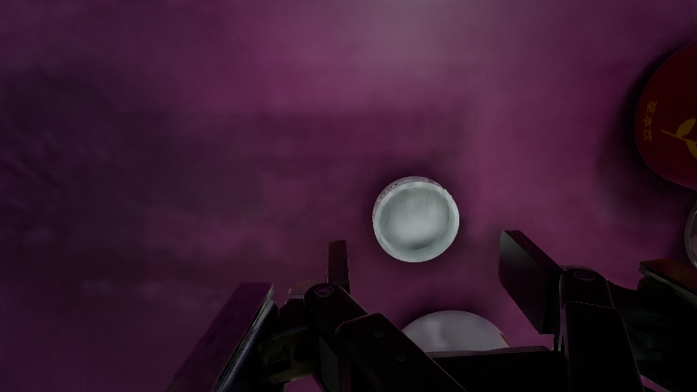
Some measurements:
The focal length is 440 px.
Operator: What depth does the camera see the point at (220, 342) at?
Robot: 9.4cm
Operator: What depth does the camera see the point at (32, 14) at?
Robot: 18.0cm
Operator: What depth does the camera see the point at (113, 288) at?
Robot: 21.7cm
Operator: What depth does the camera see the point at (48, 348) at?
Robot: 22.5cm
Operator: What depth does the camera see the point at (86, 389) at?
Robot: 23.3cm
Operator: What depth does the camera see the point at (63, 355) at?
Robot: 22.7cm
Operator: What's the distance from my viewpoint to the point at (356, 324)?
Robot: 9.7cm
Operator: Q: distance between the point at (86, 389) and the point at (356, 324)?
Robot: 21.0cm
